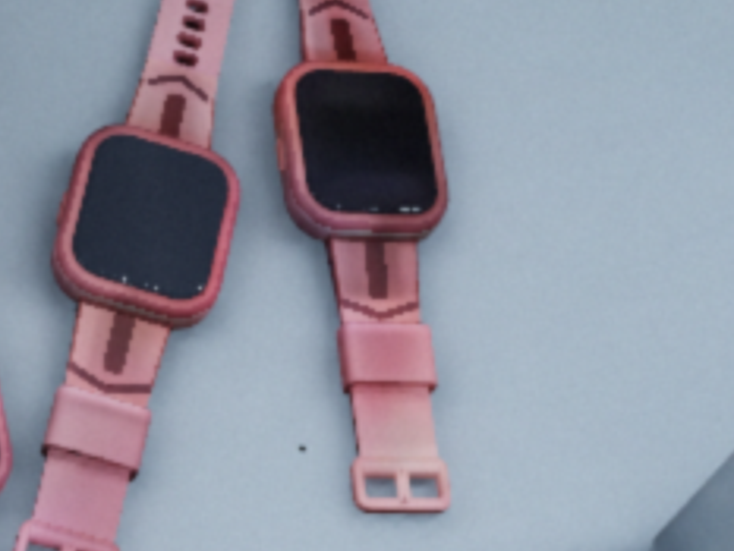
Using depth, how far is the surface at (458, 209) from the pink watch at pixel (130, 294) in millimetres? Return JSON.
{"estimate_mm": 106}

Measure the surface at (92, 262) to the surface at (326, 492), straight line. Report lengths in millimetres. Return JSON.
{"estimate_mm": 83}

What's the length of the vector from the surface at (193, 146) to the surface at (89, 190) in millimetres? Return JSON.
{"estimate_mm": 33}

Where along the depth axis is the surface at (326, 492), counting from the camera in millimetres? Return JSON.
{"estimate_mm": 750}

